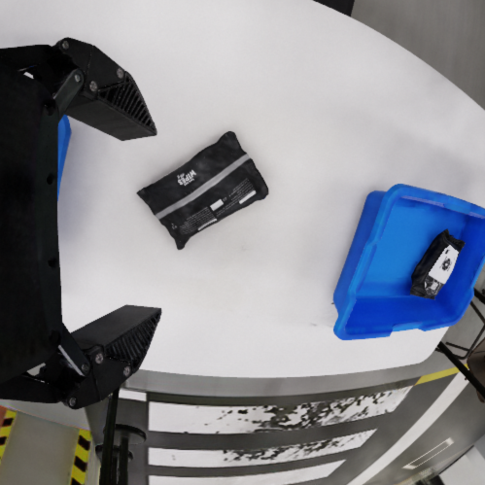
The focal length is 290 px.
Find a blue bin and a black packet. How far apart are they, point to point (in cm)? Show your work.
Blue bin: at (390, 247), depth ≈ 44.5 cm
Black packet: at (206, 179), depth ≈ 31.6 cm
Gap across the image ≈ 29.1 cm
Depth gap = 44.5 - 31.6 = 12.9 cm
Straight-line distance = sqrt(gap across the image^2 + depth gap^2) = sqrt(29.1^2 + 12.9^2) = 31.8 cm
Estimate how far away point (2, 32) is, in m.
0.216
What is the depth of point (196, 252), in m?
0.381
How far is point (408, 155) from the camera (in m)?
0.394
